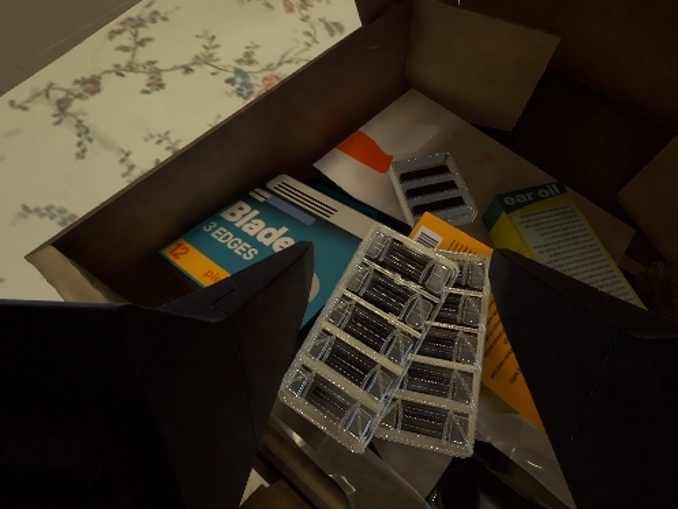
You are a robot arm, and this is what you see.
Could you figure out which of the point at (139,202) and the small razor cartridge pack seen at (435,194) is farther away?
the small razor cartridge pack seen at (435,194)
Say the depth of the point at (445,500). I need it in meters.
approximately 0.157 meters
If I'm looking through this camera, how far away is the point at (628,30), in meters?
approximately 0.194 meters
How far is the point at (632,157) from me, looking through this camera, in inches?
approximately 9.7 inches
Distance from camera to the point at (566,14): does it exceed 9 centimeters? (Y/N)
Y
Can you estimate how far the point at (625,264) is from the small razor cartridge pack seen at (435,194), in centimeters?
approximately 16.2 centimeters
